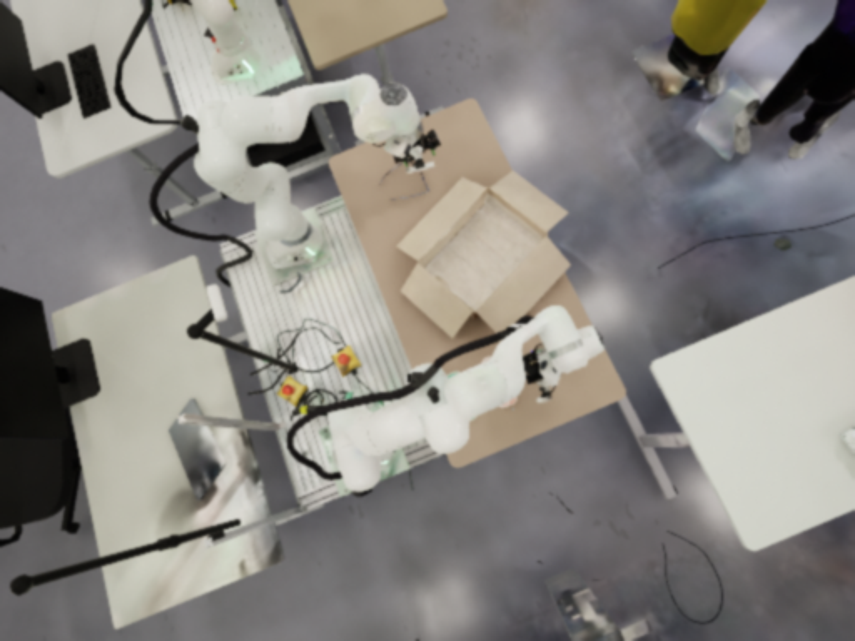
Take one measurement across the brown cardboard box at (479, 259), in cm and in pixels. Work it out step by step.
Physical span ≈ 56.9 cm
Opposite edges: (427, 316), (542, 192)
Span in pixels = √((542 - 427)² + (316 - 192)²) = 169 px
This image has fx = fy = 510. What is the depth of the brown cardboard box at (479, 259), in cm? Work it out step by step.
Distance from the camera = focal length · physical span / span in pixels = 510 · 56.9 / 169 = 171.7 cm
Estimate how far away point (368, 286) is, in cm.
192.4
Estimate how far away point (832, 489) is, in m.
1.481
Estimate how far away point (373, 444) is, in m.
1.268
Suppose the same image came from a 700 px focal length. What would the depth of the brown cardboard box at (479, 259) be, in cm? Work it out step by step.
Distance from the camera = focal length · physical span / span in pixels = 700 · 56.9 / 169 = 235.7 cm
